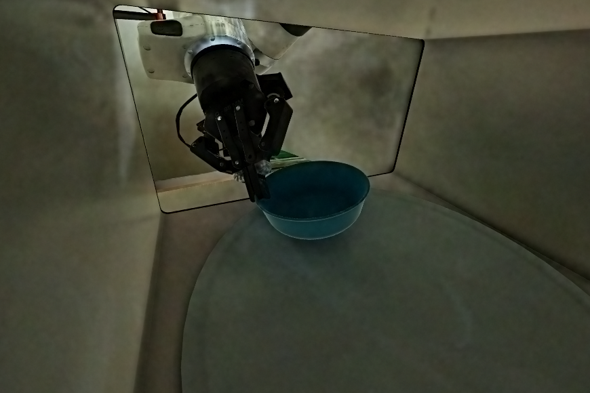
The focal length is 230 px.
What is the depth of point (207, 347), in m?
0.144
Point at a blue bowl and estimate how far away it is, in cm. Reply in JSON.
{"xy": [294, 192], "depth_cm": 28.6}
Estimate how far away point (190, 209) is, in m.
0.282
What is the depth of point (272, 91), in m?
0.340
